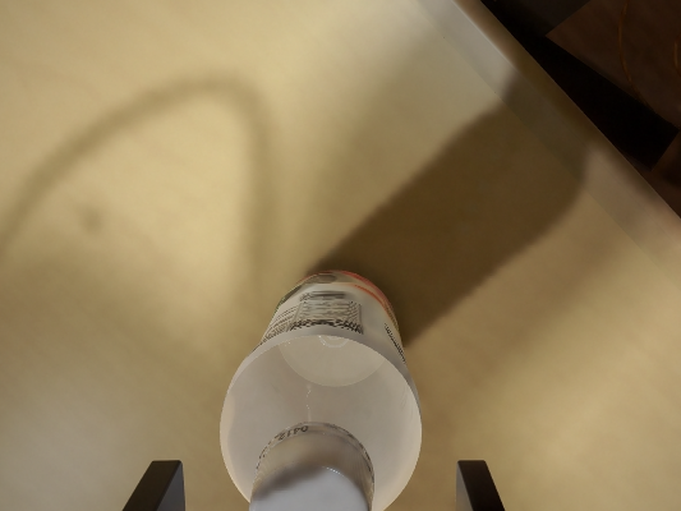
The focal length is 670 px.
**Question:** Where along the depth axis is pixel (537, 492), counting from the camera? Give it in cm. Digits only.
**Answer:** 37.6

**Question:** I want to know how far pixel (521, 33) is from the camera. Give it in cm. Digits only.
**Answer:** 100.1

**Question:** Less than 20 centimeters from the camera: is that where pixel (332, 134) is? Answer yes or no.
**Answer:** no

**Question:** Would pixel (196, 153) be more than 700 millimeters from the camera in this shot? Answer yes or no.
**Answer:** no

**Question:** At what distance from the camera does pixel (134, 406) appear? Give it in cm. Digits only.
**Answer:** 37.5

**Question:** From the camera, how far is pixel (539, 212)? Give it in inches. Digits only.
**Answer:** 14.1

